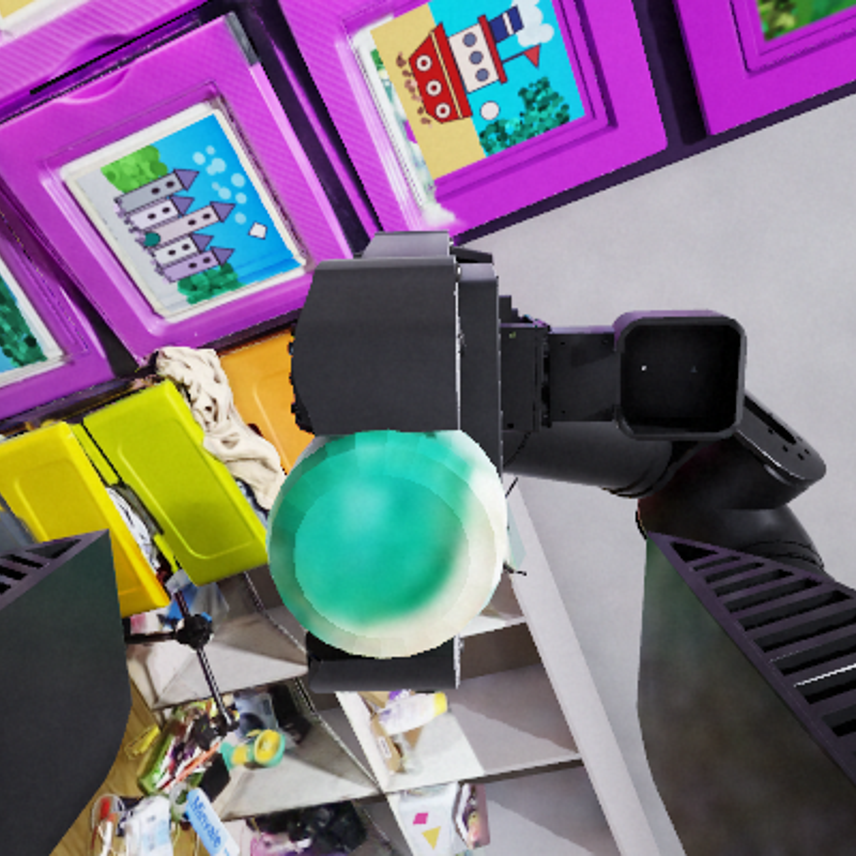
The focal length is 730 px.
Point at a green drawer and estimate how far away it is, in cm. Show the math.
Location: (200, 491)
Edge pixels: (128, 396), (246, 571)
Size in pixels = √((246 - 128)² + (571 - 396)²) = 211 px
Actual size ≈ 31.3 cm
Depth = focal length × actual size / size in pixels = 730 × 31.3 / 211 = 108.3 cm
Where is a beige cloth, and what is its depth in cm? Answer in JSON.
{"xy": [230, 446], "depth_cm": 104.6}
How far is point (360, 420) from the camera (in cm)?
11.4
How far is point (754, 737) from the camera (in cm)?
5.7
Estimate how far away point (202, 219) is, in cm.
93.3
